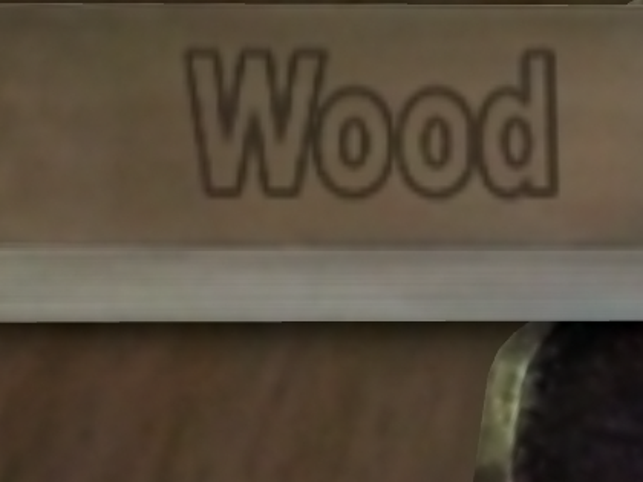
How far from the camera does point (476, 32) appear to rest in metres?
0.097

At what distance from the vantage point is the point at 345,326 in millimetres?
121

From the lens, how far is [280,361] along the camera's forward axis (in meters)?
0.120

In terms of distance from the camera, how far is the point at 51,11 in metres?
0.099

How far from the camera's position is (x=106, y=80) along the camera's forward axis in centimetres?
9.8

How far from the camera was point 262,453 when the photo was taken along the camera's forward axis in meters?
0.119

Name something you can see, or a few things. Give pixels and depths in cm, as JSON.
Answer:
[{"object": "small wooden block", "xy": [535, 103], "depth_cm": 9.6}]
